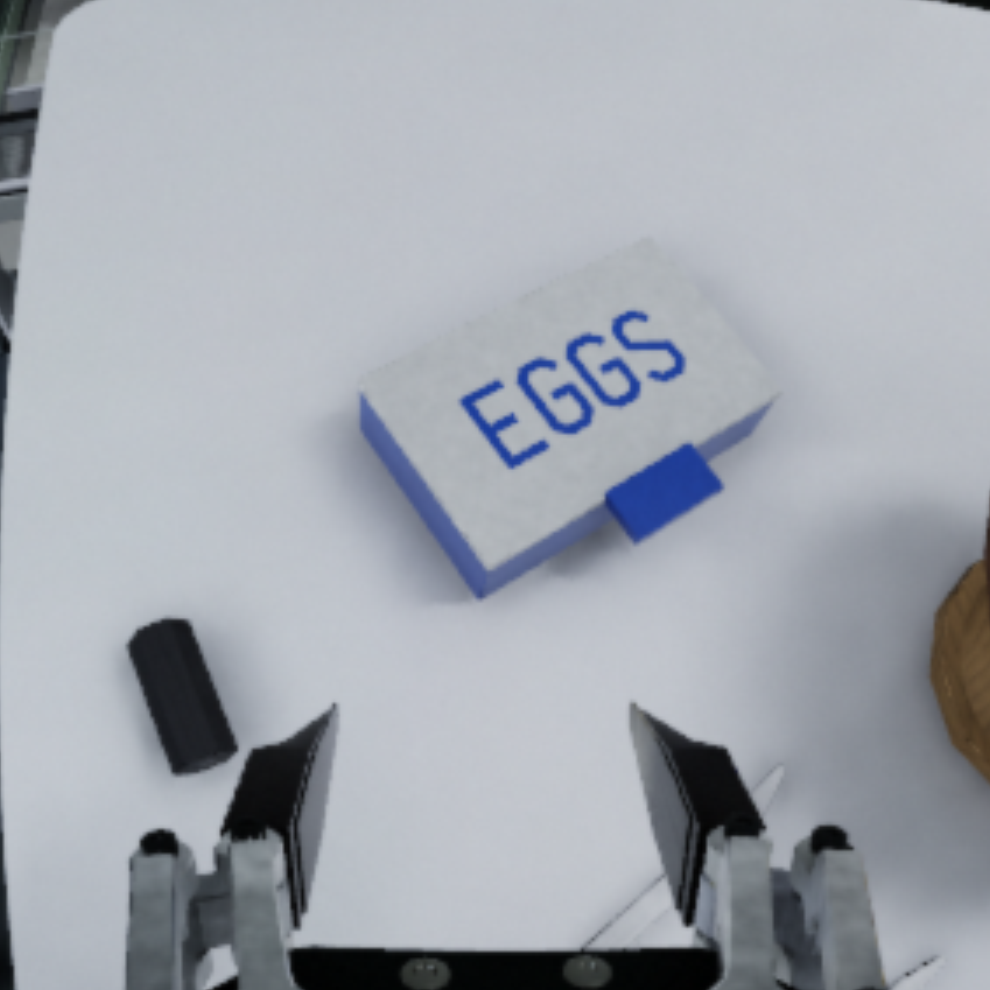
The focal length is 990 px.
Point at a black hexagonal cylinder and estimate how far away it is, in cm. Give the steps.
Position in the image: (197, 722)
Opposite edges: (152, 623), (209, 769)
Apparent size = √((209 − 152)² + (769 − 623)²) = 157 px
Actual size ≈ 4.9 cm
Depth = focal length × actual size / apparent size = 990 × 4.9 / 157 = 30.9 cm
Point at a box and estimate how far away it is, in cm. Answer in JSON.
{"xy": [575, 362], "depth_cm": 32.5}
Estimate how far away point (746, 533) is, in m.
0.347
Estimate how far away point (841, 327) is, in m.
0.382
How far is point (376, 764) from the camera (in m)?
0.311
